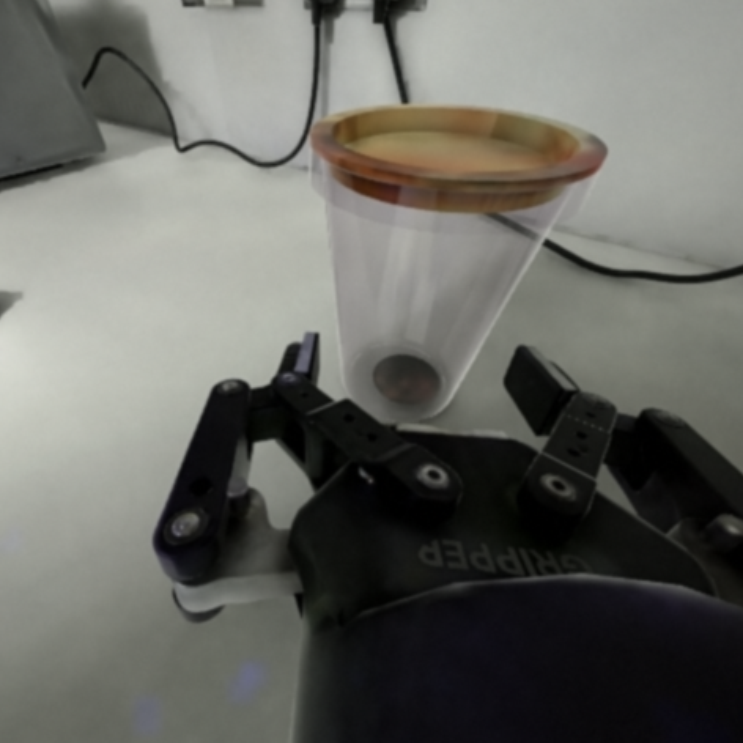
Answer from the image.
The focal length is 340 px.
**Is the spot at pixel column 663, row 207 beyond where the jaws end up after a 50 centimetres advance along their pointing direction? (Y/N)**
N.

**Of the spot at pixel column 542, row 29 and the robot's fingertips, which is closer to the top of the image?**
The spot at pixel column 542, row 29.

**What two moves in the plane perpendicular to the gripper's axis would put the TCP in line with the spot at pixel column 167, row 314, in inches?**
Left: 6.8 inches and down: 1.0 inches.

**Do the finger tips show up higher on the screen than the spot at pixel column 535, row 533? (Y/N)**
Y.

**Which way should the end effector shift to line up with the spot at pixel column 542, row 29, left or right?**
Right.

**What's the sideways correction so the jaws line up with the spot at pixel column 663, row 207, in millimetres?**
Right: 258 millimetres.

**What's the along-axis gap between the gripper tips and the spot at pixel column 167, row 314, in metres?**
~0.093 metres.

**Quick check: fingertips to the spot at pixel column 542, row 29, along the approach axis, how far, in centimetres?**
~25.0 centimetres.

